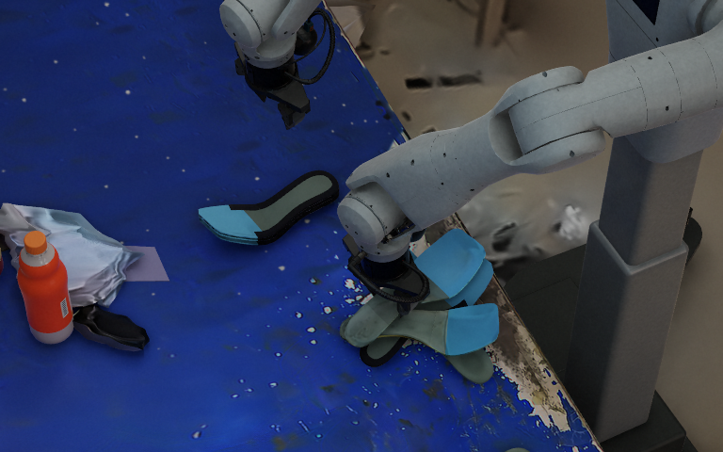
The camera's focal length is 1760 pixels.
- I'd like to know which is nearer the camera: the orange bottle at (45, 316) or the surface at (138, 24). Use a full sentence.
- Between the orange bottle at (45, 316) and the surface at (138, 24), the one that comes first in depth is the orange bottle at (45, 316).
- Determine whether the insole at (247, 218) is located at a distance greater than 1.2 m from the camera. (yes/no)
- Yes.
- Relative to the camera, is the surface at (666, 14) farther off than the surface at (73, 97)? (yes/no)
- No.
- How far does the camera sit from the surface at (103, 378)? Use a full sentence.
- Along the camera's viewing axis, the surface at (103, 378) is 2.51 m out.
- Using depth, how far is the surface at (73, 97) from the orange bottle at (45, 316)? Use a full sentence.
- The distance from the surface at (73, 97) to the orange bottle at (45, 316) is 0.50 m.
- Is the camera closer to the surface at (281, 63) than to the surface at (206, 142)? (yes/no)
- Yes.
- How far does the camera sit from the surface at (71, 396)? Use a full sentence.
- Along the camera's viewing axis, the surface at (71, 396) is 2.49 m out.
